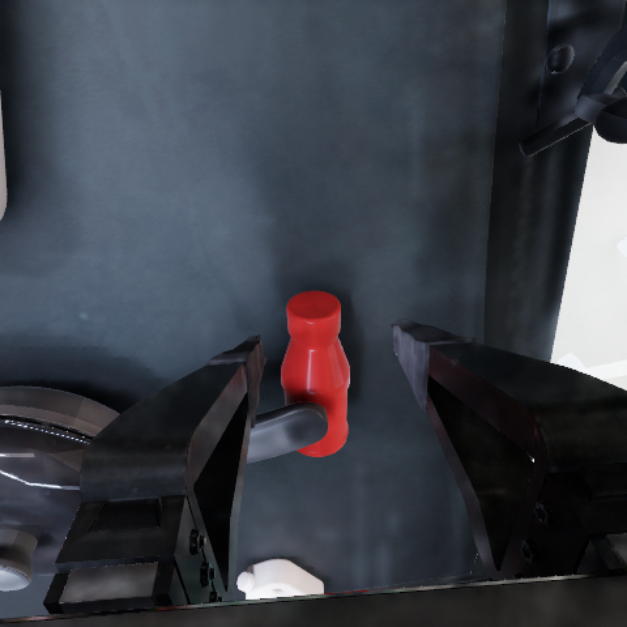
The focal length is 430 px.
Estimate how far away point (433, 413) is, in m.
0.125
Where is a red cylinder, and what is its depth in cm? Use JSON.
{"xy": [316, 323], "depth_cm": 15.0}
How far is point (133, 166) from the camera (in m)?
0.140
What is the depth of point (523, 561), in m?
0.086
